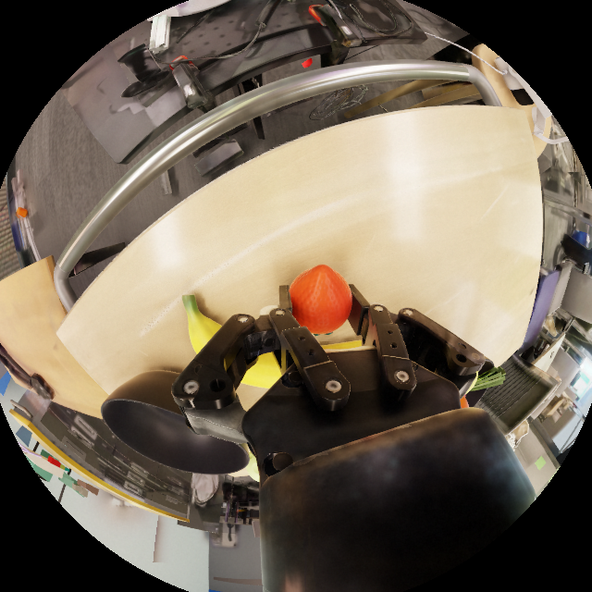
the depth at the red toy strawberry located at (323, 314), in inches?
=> roughly 5.0 in
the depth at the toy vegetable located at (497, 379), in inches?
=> roughly 6.0 in
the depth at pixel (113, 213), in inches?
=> roughly 5.7 in
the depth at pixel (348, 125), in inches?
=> roughly 4.6 in
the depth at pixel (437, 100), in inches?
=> roughly 17.5 in
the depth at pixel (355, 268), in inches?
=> roughly 6.6 in
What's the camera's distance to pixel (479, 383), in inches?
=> roughly 6.8 in
